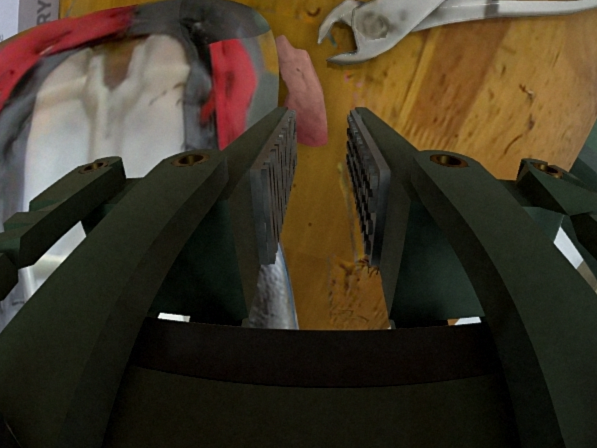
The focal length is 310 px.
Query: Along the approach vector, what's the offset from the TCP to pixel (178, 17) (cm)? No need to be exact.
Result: 4
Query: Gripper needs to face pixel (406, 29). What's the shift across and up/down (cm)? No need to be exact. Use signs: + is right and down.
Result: [+4, -5]
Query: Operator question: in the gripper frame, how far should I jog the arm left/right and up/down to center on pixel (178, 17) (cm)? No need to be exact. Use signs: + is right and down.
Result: [-7, -6]
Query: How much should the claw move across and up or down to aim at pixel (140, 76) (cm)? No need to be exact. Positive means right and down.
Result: [-8, -3]
